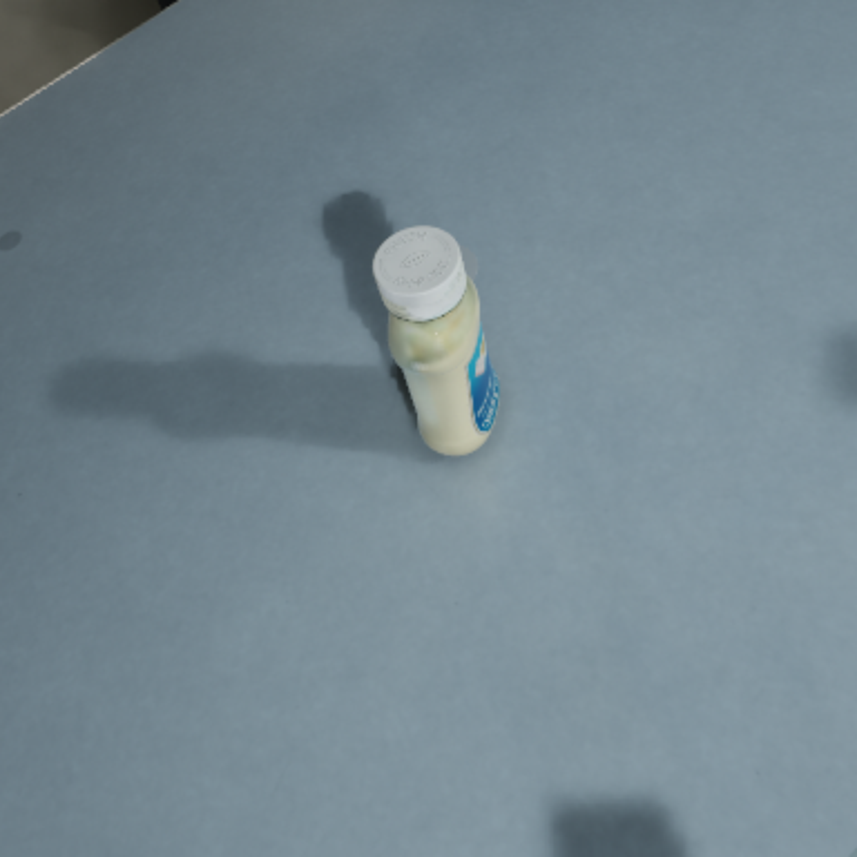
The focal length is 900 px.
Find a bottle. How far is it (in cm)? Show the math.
Pixel: (469, 387)
Edges: (408, 384), (488, 357)
Span in the image = sqrt((488 - 408)^2 + (384 - 357)^2) = 84 px
Actual span ≈ 4.5 cm
Depth = focal length * actual span / span in the image = 900 * 4.5 / 84 = 48.2 cm
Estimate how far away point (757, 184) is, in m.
0.56
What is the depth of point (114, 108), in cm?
72.0
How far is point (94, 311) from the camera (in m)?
0.61
